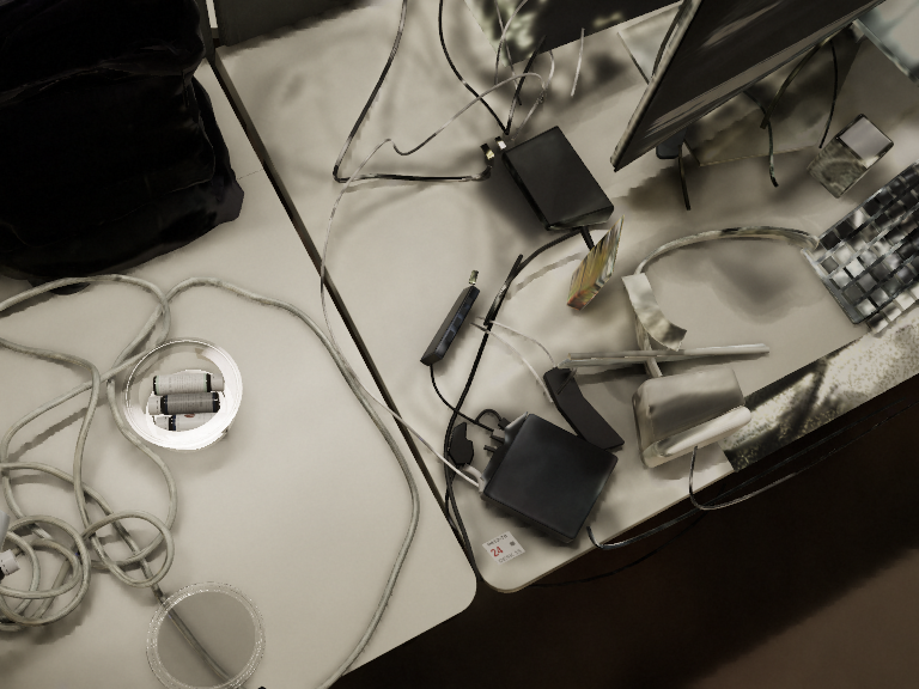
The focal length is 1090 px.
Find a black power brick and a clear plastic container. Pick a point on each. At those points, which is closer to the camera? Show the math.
Black power brick: at (554, 193), depth: about 138.1 cm
Clear plastic container: at (142, 370), depth: about 119.6 cm
Comparison: 119.6 < 138.1
Answer: clear plastic container
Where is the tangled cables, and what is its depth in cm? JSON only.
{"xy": [131, 437], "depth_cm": 119.3}
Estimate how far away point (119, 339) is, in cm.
128.1
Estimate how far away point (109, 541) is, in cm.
120.8
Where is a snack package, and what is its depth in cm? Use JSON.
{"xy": [586, 273], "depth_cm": 129.6}
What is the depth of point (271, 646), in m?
1.193
